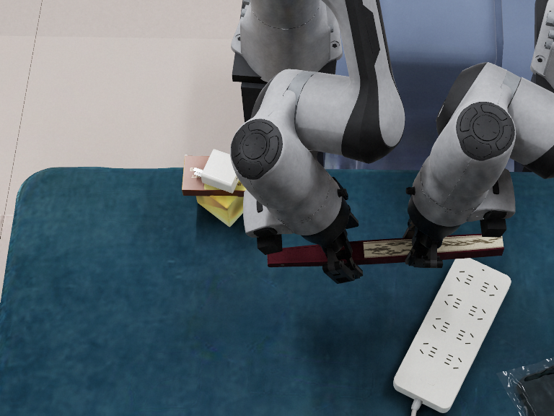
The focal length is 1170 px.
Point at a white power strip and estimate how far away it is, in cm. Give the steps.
Pixel: (462, 330)
Edges: (413, 409), (485, 265)
Apparent size = sqrt((485 - 413)^2 + (409 - 265)^2) = 161 px
Real size ≈ 24.9 cm
Depth = focal length * real size / apparent size = 1170 * 24.9 / 161 = 181.0 cm
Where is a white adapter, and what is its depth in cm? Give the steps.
Pixel: (218, 176)
Edges: (212, 186), (224, 152)
Apparent size = sqrt((224 - 212)^2 + (186 - 152)^2) = 36 px
Real size ≈ 5.4 cm
Depth = focal length * real size / apparent size = 1170 * 5.4 / 36 = 175.5 cm
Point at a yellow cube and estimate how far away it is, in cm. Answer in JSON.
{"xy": [222, 209], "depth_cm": 180.0}
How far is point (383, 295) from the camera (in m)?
1.788
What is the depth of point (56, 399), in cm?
172.9
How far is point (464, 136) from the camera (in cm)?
135.5
